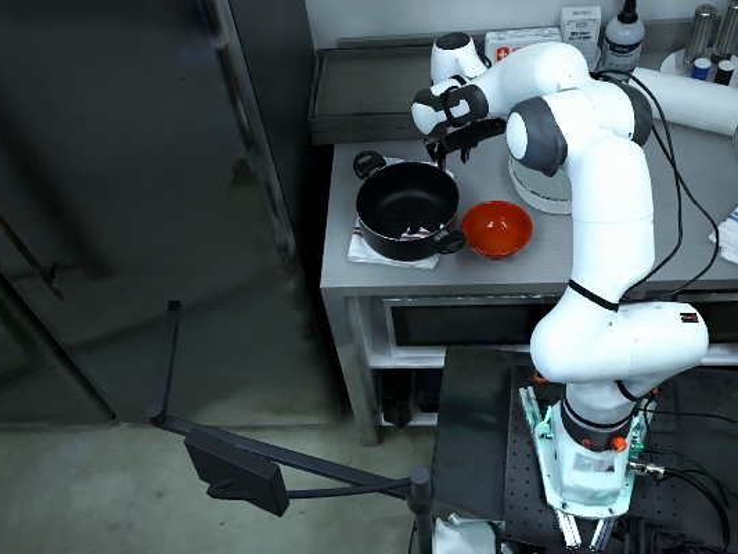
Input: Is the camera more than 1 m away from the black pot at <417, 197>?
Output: yes
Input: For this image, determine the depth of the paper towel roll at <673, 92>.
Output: 1.95 m
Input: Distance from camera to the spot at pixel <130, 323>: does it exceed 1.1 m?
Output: yes
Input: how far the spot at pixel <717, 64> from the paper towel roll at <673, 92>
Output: 0.23 m
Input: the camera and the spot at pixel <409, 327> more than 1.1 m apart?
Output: yes
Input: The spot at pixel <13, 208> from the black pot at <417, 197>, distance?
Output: 0.94 m
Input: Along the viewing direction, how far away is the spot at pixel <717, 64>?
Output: 2.07 m
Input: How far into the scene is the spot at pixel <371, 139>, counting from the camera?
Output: 2.08 m
